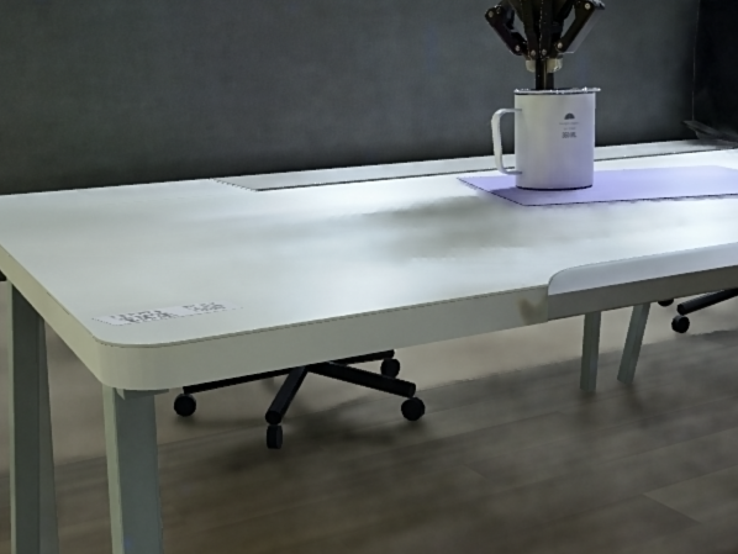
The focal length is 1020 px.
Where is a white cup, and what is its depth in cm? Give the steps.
Pixel: (559, 126)
Endpoints: (493, 141), (594, 141)
Apparent span = 594 - 493 = 101 px
True span ≈ 10.7 cm
Distance from the camera = focal length × true span / apparent span = 1020 × 10.7 / 101 = 108.1 cm
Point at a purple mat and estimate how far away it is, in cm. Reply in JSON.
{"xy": [664, 180], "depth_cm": 112.6}
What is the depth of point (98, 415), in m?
2.636
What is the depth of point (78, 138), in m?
1.237
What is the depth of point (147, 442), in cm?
69.5
